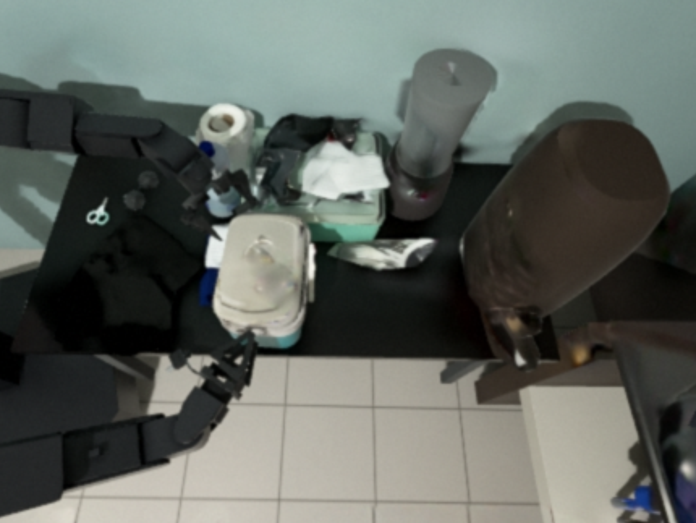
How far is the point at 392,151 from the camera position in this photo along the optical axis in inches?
42.00

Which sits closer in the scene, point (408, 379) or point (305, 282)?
point (305, 282)

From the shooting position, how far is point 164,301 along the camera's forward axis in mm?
1003

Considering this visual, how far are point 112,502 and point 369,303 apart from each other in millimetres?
1113

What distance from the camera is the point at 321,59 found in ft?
3.07

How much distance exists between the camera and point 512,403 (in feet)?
5.53

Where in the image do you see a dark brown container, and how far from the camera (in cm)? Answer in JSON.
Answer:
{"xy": [531, 243], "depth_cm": 82.7}

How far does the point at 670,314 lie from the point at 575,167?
3.490 feet

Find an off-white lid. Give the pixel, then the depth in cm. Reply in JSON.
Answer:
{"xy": [266, 250], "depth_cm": 88.9}

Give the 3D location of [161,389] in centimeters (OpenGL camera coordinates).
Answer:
(-66.1, -44.2, -163.5)

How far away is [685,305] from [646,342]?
24.17 inches

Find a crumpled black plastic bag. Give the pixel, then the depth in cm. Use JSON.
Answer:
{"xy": [311, 131], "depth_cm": 107.2}

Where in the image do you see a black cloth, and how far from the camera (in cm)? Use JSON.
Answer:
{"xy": [152, 259], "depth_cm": 105.4}

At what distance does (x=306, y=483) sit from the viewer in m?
1.56

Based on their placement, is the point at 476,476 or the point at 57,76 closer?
the point at 57,76

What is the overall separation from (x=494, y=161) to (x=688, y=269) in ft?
2.28

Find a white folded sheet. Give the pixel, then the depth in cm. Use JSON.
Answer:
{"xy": [334, 162], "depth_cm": 105.3}

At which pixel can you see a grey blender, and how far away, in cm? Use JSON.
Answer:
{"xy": [398, 198], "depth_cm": 111.1}

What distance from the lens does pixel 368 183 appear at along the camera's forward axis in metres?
1.03

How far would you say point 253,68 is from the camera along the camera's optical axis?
955mm

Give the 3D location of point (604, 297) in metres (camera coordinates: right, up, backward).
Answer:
(0.997, -0.128, -1.820)

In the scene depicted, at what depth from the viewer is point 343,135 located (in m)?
1.08

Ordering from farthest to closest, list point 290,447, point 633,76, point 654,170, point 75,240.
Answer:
1. point 290,447
2. point 75,240
3. point 633,76
4. point 654,170
